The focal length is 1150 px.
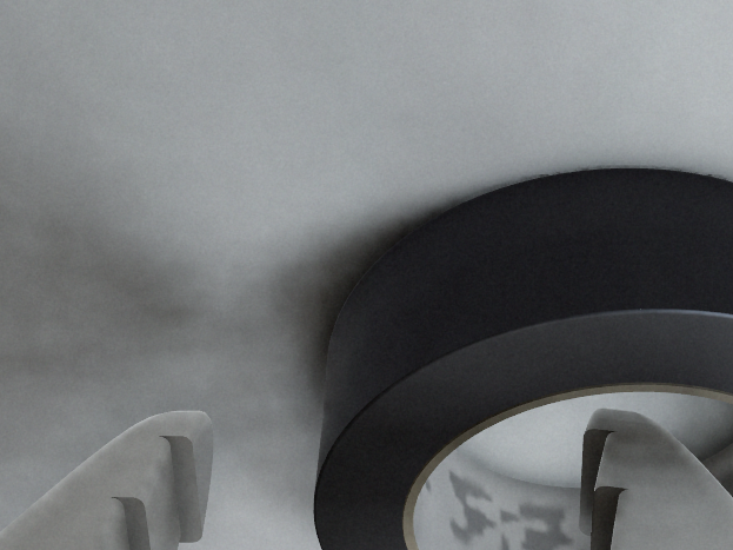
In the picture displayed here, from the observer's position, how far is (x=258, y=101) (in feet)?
0.33

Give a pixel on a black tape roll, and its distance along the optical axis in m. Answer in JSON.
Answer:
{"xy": [430, 337], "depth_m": 0.099}

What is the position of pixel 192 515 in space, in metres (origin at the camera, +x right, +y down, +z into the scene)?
(-0.016, 0.022, 0.106)

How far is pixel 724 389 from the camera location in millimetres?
97

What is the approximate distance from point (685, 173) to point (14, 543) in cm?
6.5

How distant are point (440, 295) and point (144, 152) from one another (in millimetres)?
30

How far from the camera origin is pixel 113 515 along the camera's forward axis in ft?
0.30

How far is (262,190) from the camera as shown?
10.9 centimetres

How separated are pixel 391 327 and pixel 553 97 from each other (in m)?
0.03

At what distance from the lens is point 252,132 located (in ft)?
0.34

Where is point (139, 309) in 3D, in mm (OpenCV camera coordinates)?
(-23, 3, 120)

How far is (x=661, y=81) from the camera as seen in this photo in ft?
0.32

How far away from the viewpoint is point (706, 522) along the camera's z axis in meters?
0.09

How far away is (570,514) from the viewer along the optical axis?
0.446ft
